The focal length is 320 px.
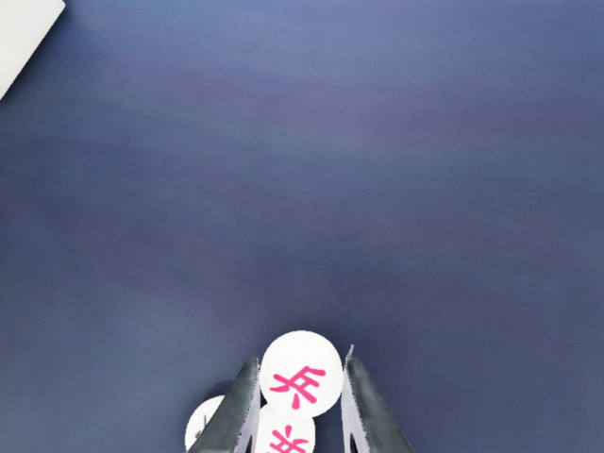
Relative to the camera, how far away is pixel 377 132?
129mm

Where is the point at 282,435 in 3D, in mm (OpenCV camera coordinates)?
(-8, 85, 129)

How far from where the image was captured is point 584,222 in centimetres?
12.9

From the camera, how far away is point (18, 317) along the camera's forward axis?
0.454 feet

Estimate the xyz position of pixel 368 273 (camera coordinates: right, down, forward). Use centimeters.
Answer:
(2.8, 2.0, 13.3)

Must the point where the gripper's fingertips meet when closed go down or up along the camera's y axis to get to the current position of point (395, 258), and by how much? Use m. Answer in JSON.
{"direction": "up", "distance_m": 0.032}

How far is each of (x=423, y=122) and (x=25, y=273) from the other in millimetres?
180

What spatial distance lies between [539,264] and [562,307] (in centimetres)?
2.1

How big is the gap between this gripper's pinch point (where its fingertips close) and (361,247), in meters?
0.055

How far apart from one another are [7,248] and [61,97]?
0.069 metres

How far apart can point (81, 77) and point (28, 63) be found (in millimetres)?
23

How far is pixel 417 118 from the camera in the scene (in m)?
0.128

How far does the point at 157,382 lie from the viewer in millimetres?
139

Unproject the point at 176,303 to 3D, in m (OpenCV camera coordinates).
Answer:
(-0.054, 0.033, 0.136)

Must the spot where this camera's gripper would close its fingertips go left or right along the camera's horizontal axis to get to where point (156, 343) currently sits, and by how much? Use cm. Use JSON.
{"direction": "left", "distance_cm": 6.3}

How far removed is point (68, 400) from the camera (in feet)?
0.461

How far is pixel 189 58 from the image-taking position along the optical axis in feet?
0.424

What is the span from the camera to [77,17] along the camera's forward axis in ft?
0.424

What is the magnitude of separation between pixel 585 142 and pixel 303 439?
0.539ft

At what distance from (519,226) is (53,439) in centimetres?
22.2

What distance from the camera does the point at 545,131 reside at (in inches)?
5.01

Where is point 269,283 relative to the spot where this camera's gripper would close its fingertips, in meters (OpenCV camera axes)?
(-0.014, -0.021, 0.035)
